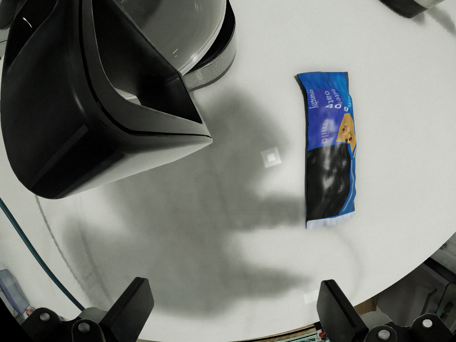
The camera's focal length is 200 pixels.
tool-frame move to the blue black packet at (328, 199) = 8.0 cm right, 2.8 cm up and 6.9 cm forward
the point at (219, 140) position wrt fingertips = 1.5 cm left, 7.9 cm up and 8.0 cm forward
measured depth of the point at (207, 313) = 17.7 cm
the point at (340, 262) L/R of the fingertips = right
